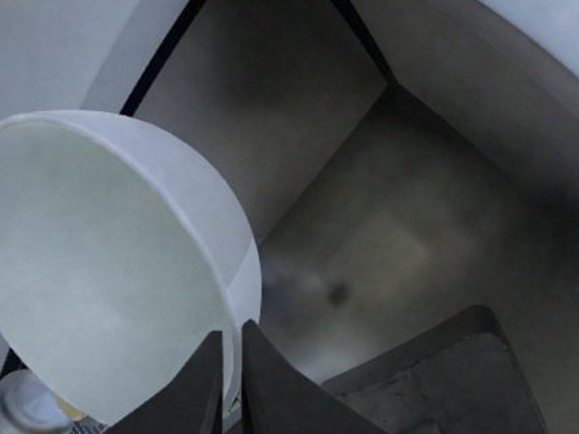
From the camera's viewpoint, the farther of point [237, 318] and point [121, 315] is point [121, 315].
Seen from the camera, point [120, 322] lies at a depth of 15.7cm.
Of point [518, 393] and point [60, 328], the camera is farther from point [518, 393].
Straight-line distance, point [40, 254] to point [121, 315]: 4.5cm.
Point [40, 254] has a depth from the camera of 14.3cm.
